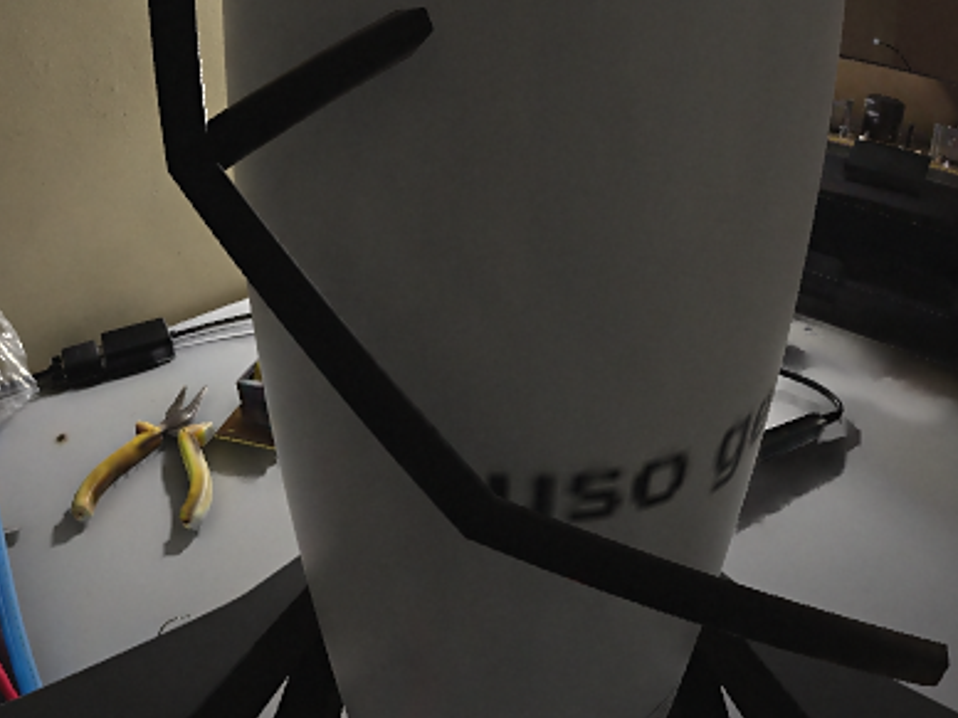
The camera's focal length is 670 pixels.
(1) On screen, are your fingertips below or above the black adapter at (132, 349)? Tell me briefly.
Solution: The fingertips appear below the black adapter at (132, 349) in the image.
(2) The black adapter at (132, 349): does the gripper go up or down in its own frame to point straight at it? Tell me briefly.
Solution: Move down.
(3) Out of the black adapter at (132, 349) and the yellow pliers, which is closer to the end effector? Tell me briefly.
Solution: The nearer one: the yellow pliers.
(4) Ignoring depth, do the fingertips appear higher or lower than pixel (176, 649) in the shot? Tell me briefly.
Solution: The fingertips are higher in the shot.
